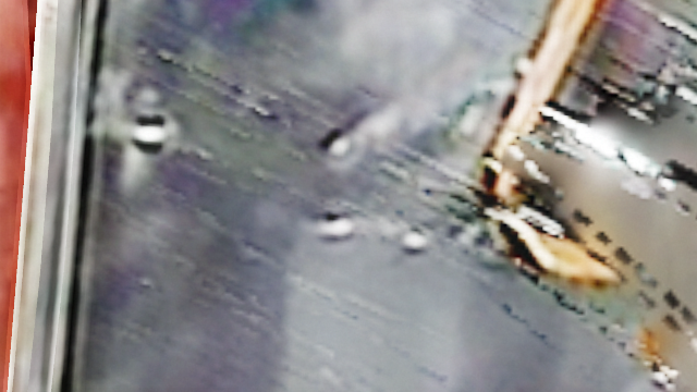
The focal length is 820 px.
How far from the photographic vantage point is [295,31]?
9.7 cm

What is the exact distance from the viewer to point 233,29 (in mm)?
97

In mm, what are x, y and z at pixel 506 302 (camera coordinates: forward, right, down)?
(97, 19, 12)

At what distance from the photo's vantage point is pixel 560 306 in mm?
96

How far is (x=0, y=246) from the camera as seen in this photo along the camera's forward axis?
24.4 centimetres

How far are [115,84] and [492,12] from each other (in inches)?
1.78

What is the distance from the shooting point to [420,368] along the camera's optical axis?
0.097 meters

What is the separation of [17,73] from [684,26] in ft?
0.658

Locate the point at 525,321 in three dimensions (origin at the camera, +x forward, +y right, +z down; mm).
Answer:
(96, 21, 15)

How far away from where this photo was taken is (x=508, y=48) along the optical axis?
0.096 metres

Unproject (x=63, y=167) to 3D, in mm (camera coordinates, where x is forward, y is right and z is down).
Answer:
(96, -33, -3)

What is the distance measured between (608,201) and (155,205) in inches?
2.09

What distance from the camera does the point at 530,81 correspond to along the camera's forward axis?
0.315 feet

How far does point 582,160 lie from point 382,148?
2.3 cm

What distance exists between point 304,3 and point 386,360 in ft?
0.141

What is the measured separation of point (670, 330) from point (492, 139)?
30mm

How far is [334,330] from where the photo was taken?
0.320 ft

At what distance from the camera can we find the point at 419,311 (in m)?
0.097
